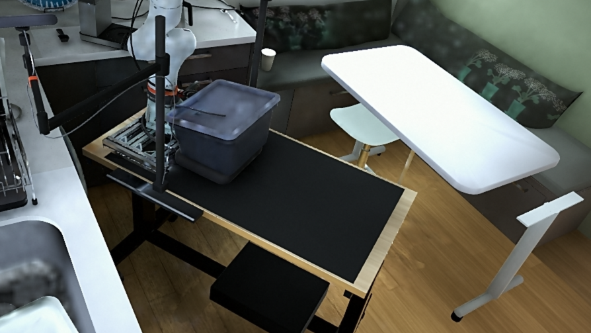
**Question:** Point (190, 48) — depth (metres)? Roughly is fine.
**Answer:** 1.9 m

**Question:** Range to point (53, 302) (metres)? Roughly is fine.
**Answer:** 1.3 m

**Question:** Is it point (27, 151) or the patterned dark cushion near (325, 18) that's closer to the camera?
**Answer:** point (27, 151)

